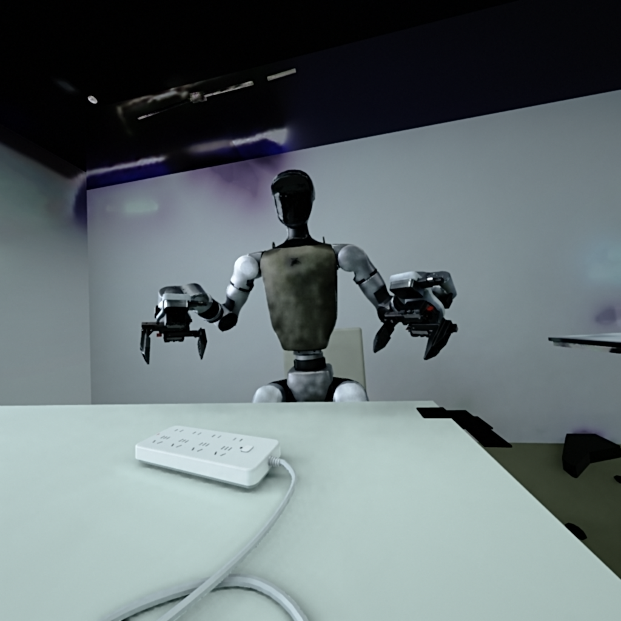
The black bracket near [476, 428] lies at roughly 40.0 centimetres from the camera.
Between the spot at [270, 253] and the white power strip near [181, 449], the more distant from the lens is the spot at [270, 253].
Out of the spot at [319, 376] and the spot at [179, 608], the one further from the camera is the spot at [319, 376].
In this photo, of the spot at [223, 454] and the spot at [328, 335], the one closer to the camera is the spot at [223, 454].
